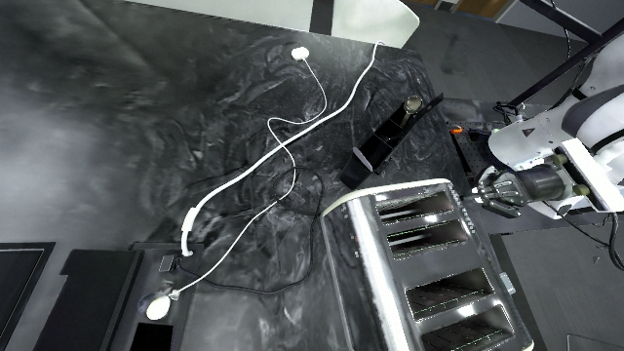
| farther item, point x=595, y=223 vs the short metal cylinder near x=412, y=104 | point x=595, y=223 |
| farther object (the white power cable near x=192, y=211 | point x=255, y=42) | point x=255, y=42 |
| nearer of point x=542, y=12 and the black outlet lid near x=97, y=301 | the black outlet lid near x=97, y=301 |
| farther one between the white round plug near x=155, y=307 and point x=83, y=95 | point x=83, y=95 |
| point x=143, y=306 camera depth | 13.3 inches |
